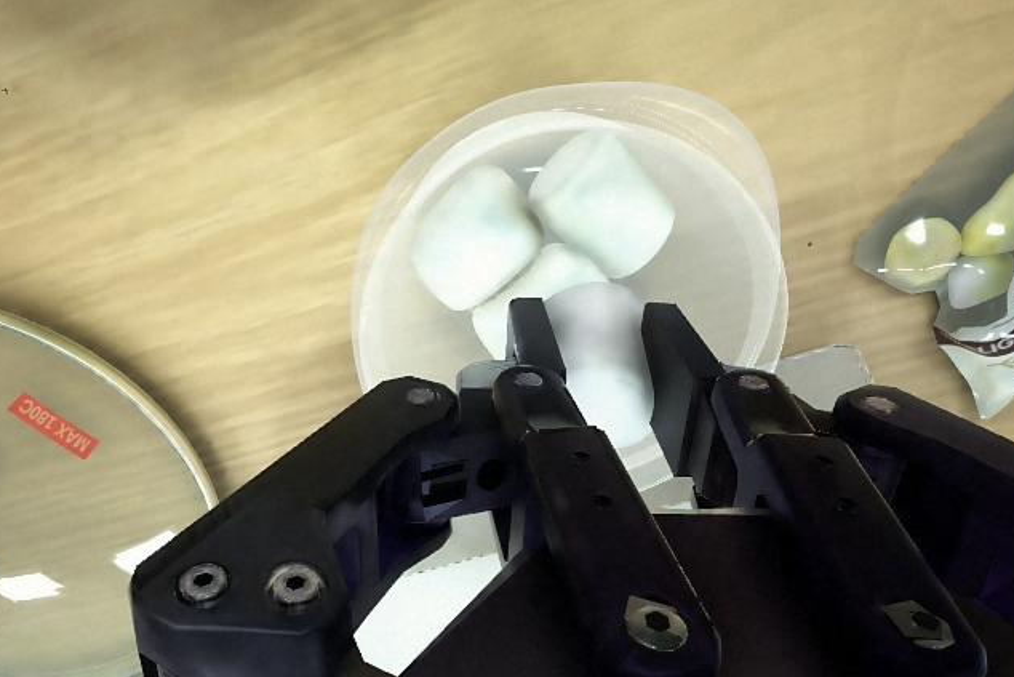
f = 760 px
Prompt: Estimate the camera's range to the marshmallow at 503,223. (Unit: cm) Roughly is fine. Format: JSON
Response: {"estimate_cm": 18}

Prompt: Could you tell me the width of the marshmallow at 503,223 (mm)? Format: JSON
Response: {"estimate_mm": 34}

